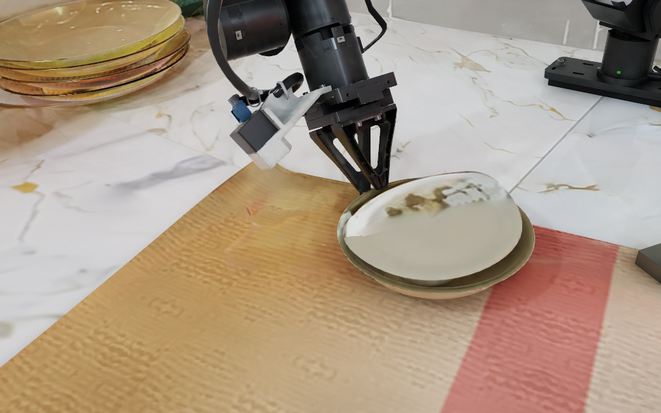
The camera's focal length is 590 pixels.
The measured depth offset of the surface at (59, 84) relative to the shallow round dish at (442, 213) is 34 cm.
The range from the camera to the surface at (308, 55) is 54 cm.
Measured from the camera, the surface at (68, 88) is 87 cm away.
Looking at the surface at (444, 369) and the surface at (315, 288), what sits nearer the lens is the surface at (444, 369).
